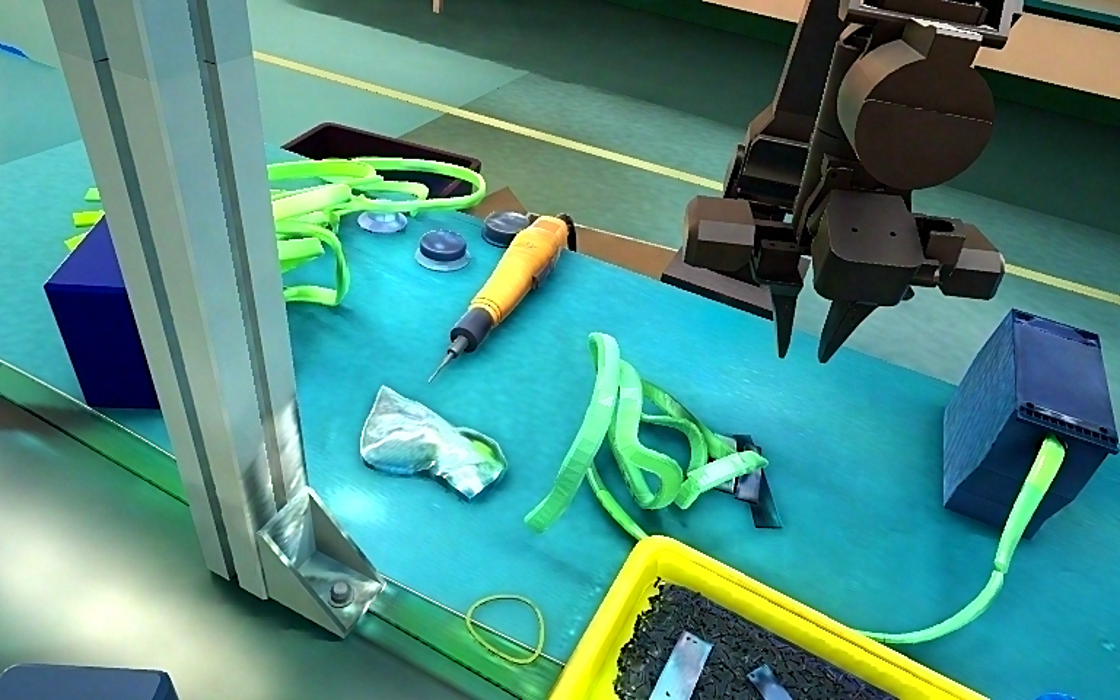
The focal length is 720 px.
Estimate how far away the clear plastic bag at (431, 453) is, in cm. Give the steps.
Physical size ≈ 10.8 cm
Opposite edges: (366, 421), (494, 485)
Apparent size = √((494 - 366)² + (485 - 421)²) = 143 px
Depth = focal length × physical size / apparent size = 720 × 10.8 / 143 = 54.4 cm
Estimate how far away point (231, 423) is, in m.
0.334
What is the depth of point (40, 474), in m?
0.472
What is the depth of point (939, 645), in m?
0.453
